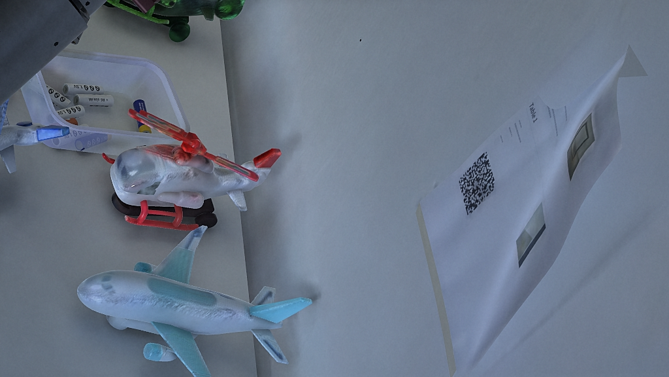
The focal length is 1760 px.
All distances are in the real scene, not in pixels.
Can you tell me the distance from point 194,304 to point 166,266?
0.07 m

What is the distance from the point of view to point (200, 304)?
70.76 inches

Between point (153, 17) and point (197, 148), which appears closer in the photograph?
point (197, 148)

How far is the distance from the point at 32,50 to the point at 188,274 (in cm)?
49.7

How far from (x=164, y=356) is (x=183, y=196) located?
0.21m

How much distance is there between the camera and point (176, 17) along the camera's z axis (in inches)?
86.15

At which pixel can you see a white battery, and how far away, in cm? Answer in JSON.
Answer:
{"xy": [88, 99], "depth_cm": 200.8}

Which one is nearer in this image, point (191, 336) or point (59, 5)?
point (59, 5)

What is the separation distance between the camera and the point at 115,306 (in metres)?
1.76

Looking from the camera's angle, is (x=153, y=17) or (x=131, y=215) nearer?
(x=131, y=215)

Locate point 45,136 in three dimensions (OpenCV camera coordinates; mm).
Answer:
(-297, -53, 1809)

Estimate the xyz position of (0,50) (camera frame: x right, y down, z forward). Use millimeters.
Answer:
(-265, -110, 1401)

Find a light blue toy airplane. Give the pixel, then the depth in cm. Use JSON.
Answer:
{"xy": [188, 309], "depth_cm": 178.8}

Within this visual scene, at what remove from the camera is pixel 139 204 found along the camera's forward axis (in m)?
1.92

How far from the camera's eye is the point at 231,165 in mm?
1918

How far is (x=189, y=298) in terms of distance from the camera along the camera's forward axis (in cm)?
179.2

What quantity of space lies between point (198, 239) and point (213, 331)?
0.12 metres

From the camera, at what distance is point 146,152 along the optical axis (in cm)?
190.5

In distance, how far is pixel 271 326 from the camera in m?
1.85
